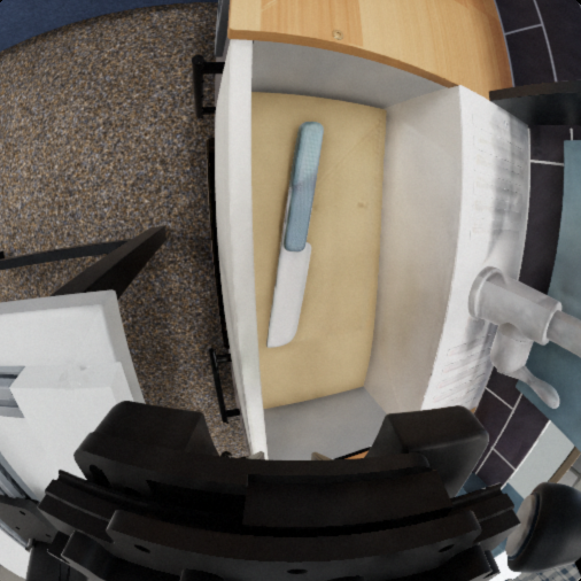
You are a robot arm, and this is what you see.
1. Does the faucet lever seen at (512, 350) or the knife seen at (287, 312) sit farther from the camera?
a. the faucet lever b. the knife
b
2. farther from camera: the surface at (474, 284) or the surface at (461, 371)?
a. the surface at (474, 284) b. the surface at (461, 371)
b
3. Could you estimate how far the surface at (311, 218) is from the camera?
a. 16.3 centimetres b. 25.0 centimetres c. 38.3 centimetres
b
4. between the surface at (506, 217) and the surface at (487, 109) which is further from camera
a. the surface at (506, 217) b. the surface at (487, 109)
a
